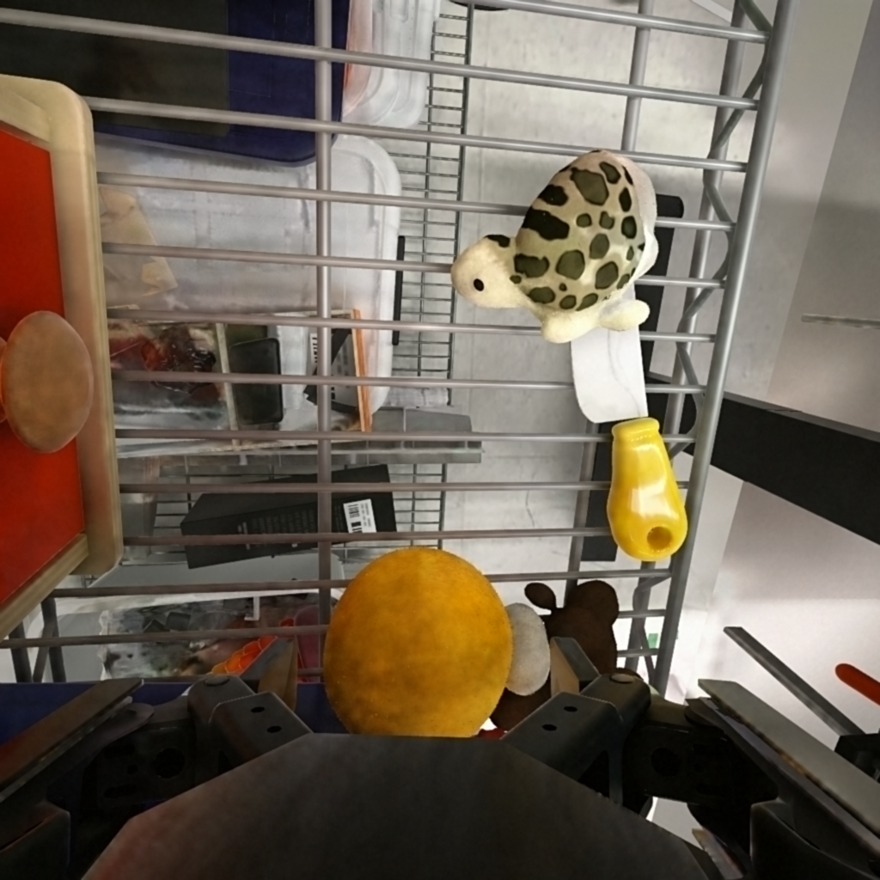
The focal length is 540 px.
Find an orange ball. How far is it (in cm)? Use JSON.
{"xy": [384, 641], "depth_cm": 15.9}
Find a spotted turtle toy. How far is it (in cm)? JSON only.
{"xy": [596, 241], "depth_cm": 16.0}
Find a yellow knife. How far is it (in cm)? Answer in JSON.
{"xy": [631, 510], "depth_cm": 20.3}
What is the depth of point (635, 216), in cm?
16.2
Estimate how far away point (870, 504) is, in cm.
44.8
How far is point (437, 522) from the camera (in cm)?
85.9
